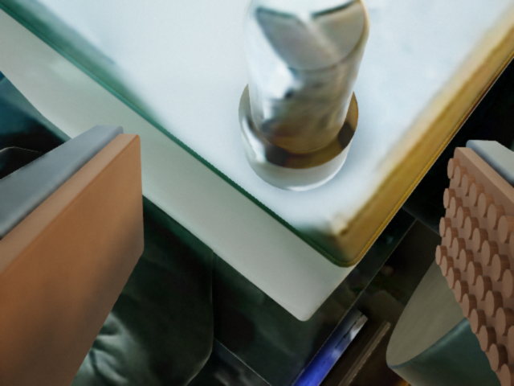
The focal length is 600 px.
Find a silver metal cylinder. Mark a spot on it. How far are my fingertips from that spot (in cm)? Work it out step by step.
Where the fingertips would meet: pixel (289, 195), depth ≈ 9.9 cm
Silver metal cylinder: pixel (289, 76), depth ≈ 10.2 cm
Ahead = object depth - fingertip depth = 10.2 - 9.9 = 0.3 cm
Right of the fingertips ≈ 0.0 cm
Down from the fingertips ≈ -2.0 cm
Total distance = √(ahead² + right² + down²) = √(0.3² + 0.0² + (-2.0)²) = 2.0 cm
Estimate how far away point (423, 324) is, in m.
0.230
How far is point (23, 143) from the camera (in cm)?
41.2
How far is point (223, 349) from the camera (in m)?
0.419
